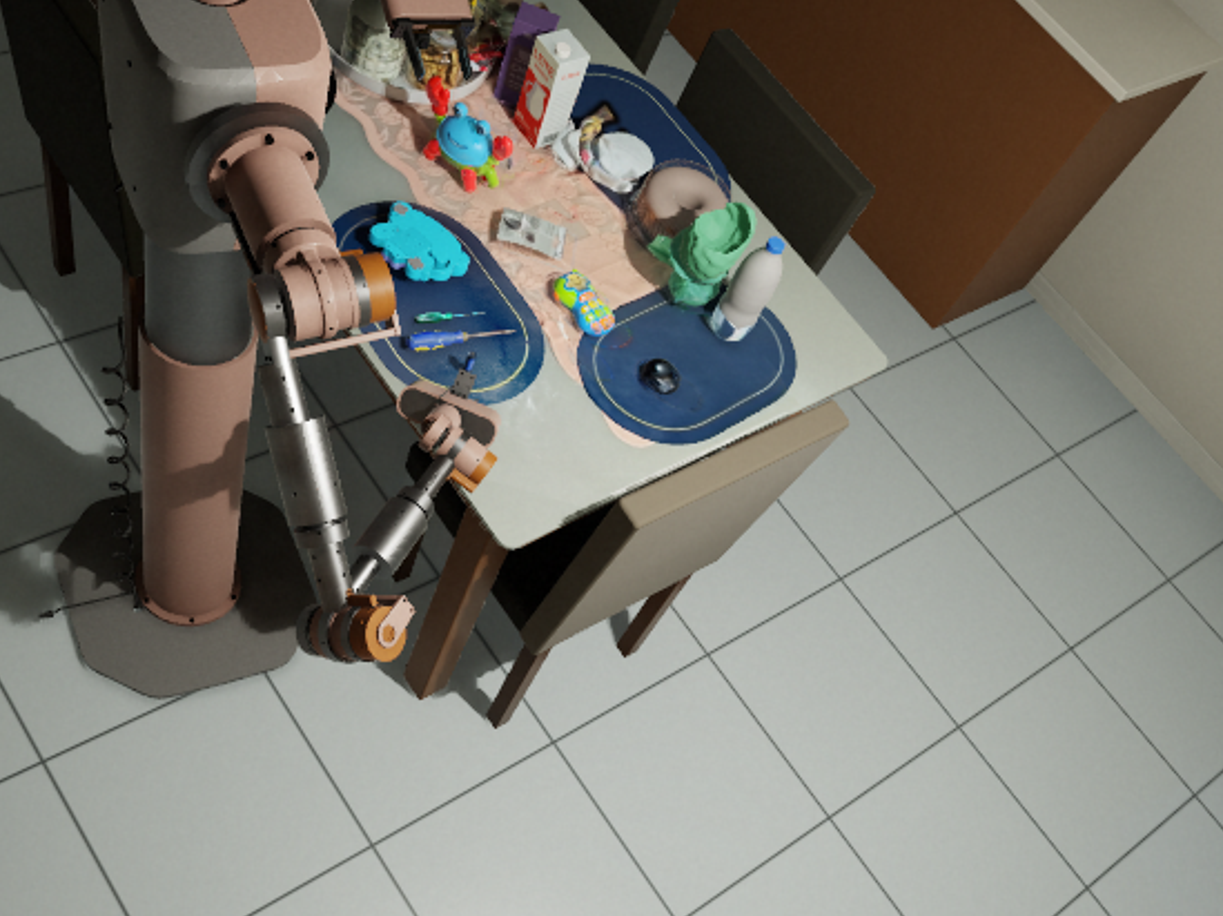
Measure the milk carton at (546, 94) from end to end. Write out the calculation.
True span ≈ 21.0 cm
Edges: (530, 144), (568, 31)
Span in pixels = √((568 − 530)² + (144 − 31)²) = 119 px
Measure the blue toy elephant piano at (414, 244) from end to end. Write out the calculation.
True span ≈ 14.7 cm
Edges: (387, 221), (453, 276)
Span in pixels = √((453 − 387)² + (276 − 221)²) = 86 px
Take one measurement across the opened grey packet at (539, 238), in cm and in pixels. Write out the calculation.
True span ≈ 12.0 cm
Edges: (499, 225), (563, 246)
Span in pixels = √((563 − 499)² + (246 − 225)²) = 67 px
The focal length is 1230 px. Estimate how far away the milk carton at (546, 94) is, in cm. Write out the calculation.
Depth = focal length × true span / span in pixels = 1230 × 21.0 / 119 = 217.1 cm
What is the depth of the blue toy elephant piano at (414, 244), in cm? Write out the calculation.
Depth = focal length × true span / span in pixels = 1230 × 14.7 / 86 = 210.2 cm
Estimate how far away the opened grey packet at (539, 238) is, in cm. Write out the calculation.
Depth = focal length × true span / span in pixels = 1230 × 12.0 / 67 = 220.3 cm
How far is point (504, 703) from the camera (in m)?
2.497
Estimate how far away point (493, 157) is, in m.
2.169
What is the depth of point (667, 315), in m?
2.211
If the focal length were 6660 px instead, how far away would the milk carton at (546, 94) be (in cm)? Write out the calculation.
Depth = focal length × true span / span in pixels = 6660 × 21.0 / 119 = 1175.3 cm
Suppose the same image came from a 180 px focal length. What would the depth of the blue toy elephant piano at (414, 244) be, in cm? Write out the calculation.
Depth = focal length × true span / span in pixels = 180 × 14.7 / 86 = 30.8 cm
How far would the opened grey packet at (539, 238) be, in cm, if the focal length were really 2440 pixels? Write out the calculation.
Depth = focal length × true span / span in pixels = 2440 × 12.0 / 67 = 437.0 cm
